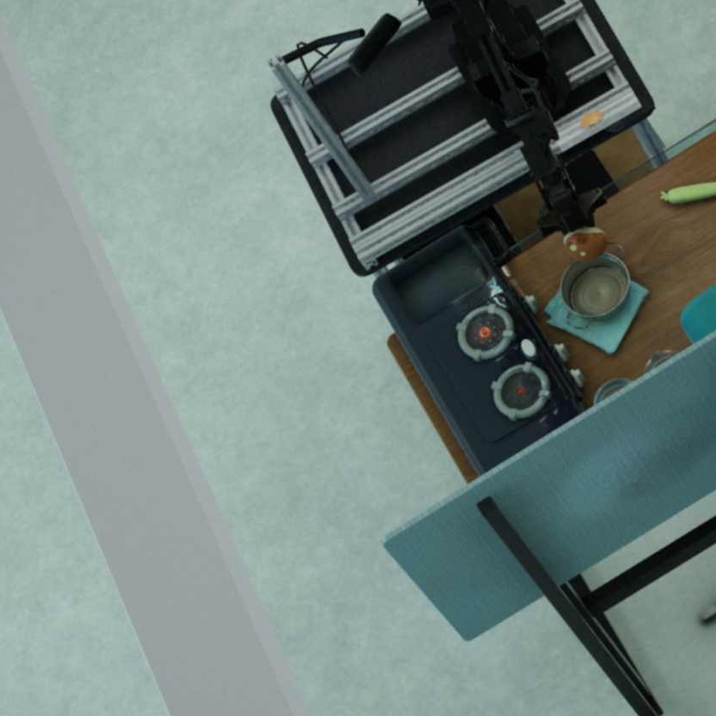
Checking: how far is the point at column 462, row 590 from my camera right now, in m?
4.37
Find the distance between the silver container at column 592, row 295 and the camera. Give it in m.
4.51
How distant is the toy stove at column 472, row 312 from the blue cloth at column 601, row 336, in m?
0.18
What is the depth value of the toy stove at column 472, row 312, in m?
4.51
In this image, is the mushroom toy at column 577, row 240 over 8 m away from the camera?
No.
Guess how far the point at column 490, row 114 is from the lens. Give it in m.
4.69
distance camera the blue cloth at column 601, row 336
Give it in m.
4.48
